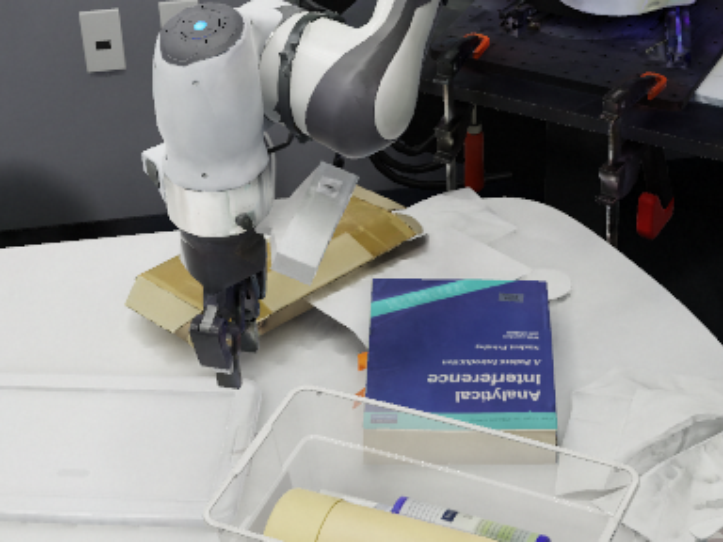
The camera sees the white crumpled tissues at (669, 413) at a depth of 5.9 feet.
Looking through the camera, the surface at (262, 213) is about 5.2 feet away.
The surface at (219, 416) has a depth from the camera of 6.2 feet.
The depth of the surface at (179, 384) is 6.3 feet.
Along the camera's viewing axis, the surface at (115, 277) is 6.8 feet out.
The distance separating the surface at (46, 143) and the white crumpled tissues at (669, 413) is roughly 5.4 feet.
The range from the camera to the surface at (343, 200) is 5.3 feet.
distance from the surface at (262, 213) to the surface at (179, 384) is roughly 1.2 feet
